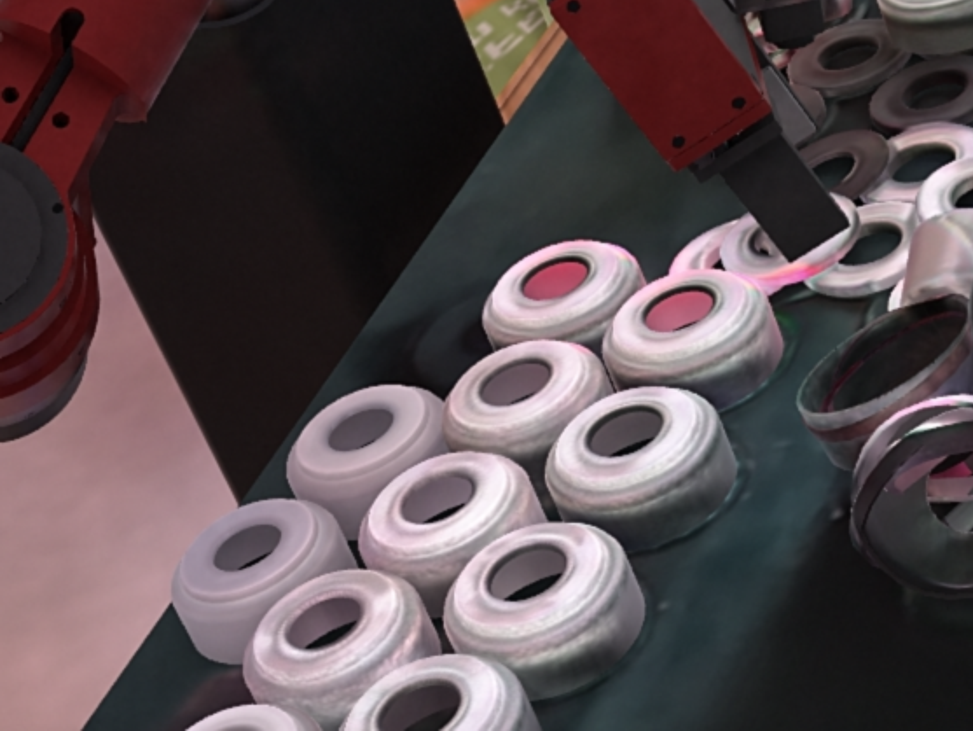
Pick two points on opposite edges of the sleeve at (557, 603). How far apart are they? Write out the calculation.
True span ≈ 6.7 cm
Opposite edges: (454, 650), (631, 571)
Span in the image = √((631 - 454)² + (650 - 571)²) = 194 px
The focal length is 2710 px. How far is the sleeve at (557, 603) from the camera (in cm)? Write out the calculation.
Depth = focal length × true span / span in the image = 2710 × 6.7 / 194 = 93.6 cm
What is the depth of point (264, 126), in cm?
130.1
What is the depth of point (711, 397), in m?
1.035
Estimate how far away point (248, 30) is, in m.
1.274
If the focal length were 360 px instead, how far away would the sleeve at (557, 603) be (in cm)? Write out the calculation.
Depth = focal length × true span / span in the image = 360 × 6.7 / 194 = 12.4 cm
